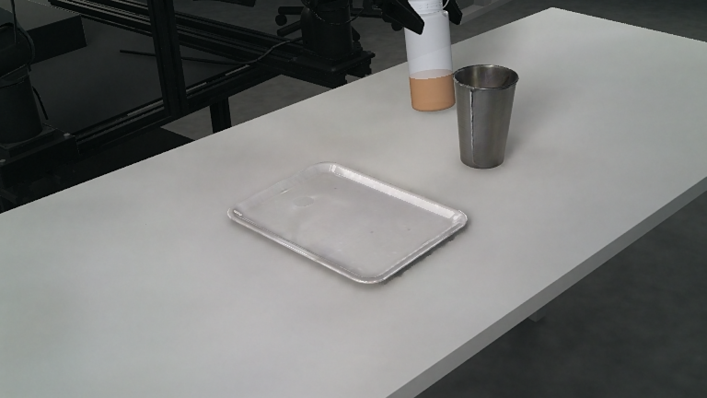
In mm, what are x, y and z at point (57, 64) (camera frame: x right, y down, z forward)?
(-600, -273, 1698)

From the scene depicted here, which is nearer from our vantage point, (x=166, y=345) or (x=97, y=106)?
(x=166, y=345)

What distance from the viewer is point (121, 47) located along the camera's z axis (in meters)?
1.773

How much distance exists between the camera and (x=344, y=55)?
1.535m

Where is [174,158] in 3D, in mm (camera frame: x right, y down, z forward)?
(-260, -59, 1216)

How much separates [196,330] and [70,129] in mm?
680

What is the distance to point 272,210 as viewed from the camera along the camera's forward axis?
1.063 metres

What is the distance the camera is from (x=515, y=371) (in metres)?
1.897

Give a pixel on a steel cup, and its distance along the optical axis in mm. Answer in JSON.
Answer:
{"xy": [476, 130], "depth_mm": 1115}

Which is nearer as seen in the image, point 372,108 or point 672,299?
point 372,108

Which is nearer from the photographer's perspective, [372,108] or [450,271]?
[450,271]

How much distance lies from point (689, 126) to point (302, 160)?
57.4 cm

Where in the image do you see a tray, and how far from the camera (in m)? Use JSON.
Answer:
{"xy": [334, 235], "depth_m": 1.005}

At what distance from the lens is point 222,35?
1.800 metres

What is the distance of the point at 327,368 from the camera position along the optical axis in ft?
2.637

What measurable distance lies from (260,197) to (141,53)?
30.12 inches

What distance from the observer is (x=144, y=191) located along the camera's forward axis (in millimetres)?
1131

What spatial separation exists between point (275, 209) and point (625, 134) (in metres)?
0.534

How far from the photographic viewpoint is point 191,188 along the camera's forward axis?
113.2 cm
